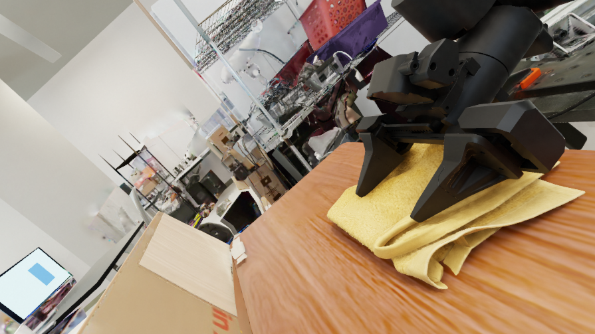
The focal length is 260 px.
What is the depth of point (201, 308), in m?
0.326
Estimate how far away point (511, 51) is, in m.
0.229
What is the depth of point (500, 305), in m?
0.172
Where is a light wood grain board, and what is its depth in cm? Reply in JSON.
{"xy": [191, 248], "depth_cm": 44.8}
